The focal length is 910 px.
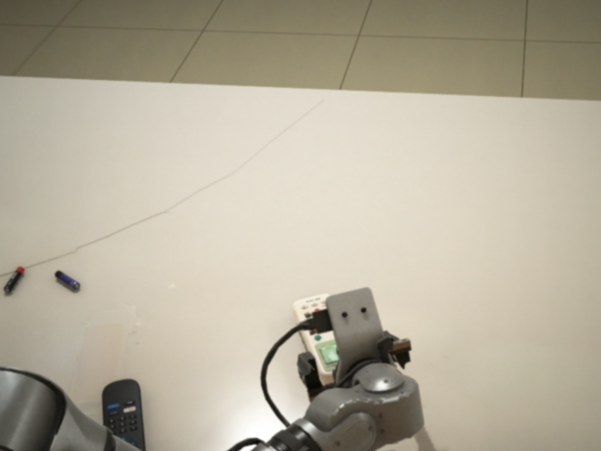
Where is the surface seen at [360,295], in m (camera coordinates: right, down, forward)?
(0.060, 0.069, 0.900)

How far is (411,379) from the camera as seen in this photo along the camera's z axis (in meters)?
0.831

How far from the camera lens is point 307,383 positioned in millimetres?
928

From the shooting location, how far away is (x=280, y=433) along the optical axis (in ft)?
2.561

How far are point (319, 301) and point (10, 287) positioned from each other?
413mm

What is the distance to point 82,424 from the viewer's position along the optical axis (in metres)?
0.680

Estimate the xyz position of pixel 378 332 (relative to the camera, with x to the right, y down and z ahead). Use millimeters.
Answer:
(76, 105, 890)

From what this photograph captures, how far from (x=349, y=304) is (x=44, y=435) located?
0.339 meters

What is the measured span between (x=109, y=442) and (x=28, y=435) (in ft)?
0.209

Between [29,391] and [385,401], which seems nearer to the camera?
[29,391]

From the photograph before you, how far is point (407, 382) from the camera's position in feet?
2.710

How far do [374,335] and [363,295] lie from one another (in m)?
0.041

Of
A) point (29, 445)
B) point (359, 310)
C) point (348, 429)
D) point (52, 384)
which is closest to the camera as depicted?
point (29, 445)

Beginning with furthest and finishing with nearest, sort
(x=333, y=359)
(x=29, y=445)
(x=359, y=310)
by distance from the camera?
1. (x=333, y=359)
2. (x=359, y=310)
3. (x=29, y=445)

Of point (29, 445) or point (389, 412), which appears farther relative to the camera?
point (389, 412)

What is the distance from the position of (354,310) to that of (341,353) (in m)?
0.044

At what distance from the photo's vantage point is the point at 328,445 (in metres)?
0.769

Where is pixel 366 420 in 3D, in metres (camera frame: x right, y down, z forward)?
(0.058, 0.170, 0.787)

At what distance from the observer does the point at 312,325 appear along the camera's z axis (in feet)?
2.932

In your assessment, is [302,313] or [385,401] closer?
[385,401]

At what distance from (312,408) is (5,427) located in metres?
0.273

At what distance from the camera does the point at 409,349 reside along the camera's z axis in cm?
93.4

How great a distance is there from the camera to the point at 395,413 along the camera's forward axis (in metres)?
0.802
